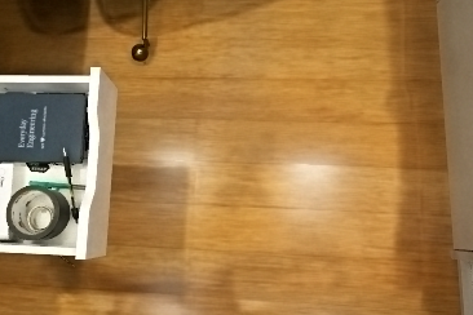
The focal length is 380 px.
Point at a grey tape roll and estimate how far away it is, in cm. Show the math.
Position in the image: (61, 217)
Opposite edges: (38, 186), (38, 240)
Size in pixels = 240 - 186 = 54 px
Real size: about 9.5 cm
Distance from the camera = focal length * real size / size in pixels = 380 * 9.5 / 54 = 66.9 cm
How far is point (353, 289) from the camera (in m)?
1.122
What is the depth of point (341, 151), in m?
1.182
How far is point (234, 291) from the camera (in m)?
1.153
